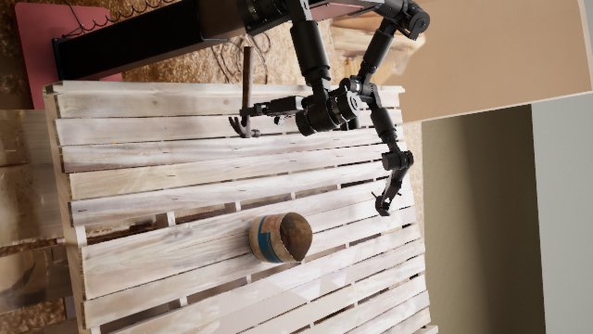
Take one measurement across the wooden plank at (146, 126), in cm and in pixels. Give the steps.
Actual size ~ 7.0 cm
Endpoints: (146, 117), (147, 141)
Apparent size = sqrt((147 - 146)**2 + (141 - 117)**2) = 24 px
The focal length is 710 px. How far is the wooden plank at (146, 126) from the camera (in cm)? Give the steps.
Depth = focal length * actual size / apparent size = 710 * 7.0 / 24 = 207.1 cm
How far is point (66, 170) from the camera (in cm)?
180.8
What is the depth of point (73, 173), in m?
1.827
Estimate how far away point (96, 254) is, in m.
1.856
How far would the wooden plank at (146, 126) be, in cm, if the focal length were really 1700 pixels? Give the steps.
Depth = focal length * actual size / apparent size = 1700 * 7.0 / 24 = 495.8 cm
